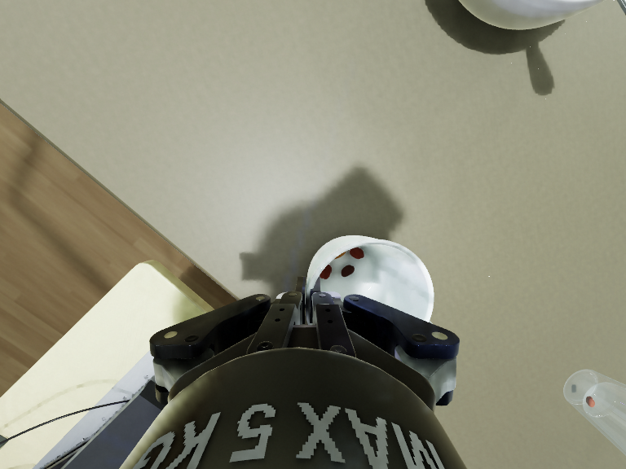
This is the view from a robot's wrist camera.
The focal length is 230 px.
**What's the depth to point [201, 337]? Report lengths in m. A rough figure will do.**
0.09 metres.

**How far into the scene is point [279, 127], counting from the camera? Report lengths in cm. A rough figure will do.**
21 centimetres.

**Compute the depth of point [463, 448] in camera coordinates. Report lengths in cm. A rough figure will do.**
29 centimetres.

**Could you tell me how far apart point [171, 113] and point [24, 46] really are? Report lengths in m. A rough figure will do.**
0.12 metres.

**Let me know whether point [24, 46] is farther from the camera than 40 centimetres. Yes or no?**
No.

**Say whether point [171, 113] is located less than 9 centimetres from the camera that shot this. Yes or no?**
No.

